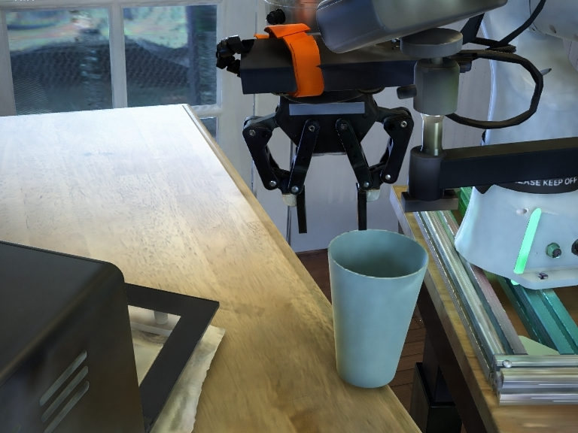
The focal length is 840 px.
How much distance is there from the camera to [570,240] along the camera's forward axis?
996 millimetres

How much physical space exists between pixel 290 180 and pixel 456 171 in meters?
0.20

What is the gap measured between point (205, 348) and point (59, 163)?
0.51m

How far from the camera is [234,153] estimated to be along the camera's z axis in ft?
8.60

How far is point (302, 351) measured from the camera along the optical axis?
820 millimetres

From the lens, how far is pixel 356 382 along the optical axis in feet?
2.53

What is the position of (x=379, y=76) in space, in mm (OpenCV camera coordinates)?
(61, -95, 565)

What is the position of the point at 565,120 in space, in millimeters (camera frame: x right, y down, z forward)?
(308, -107, 932)

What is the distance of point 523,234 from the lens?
3.206 feet

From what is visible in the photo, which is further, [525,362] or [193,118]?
[193,118]

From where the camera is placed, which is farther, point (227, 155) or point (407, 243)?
point (227, 155)

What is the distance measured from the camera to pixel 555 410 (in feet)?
2.81

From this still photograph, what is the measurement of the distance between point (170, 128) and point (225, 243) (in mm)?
396

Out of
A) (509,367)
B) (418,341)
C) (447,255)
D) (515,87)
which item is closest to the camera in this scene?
(509,367)

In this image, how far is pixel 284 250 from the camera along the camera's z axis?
100.3 centimetres

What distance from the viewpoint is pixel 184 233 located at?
40.46 inches

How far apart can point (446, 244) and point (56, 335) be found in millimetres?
696
